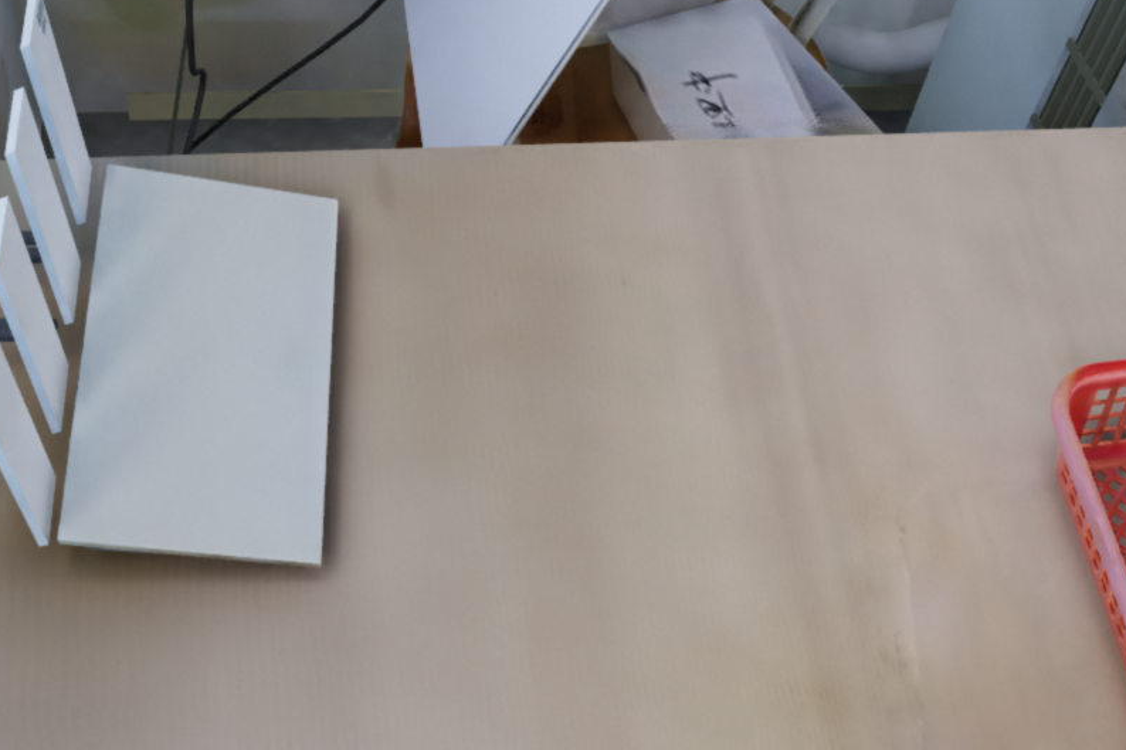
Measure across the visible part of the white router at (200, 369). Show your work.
Actual size: about 12.6 cm
Edges: (82, 354), (328, 386)
Apparent size = sqrt((328 - 82)^2 + (386 - 354)^2) = 248 px
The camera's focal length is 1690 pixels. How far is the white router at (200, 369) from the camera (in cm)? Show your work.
Distance from the camera = focal length * actual size / apparent size = 1690 * 12.6 / 248 = 85.9 cm
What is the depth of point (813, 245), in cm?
104.0
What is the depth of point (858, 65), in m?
1.966
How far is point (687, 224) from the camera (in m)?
1.035
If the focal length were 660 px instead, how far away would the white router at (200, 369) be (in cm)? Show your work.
Distance from the camera = focal length * actual size / apparent size = 660 * 12.6 / 248 = 33.5 cm
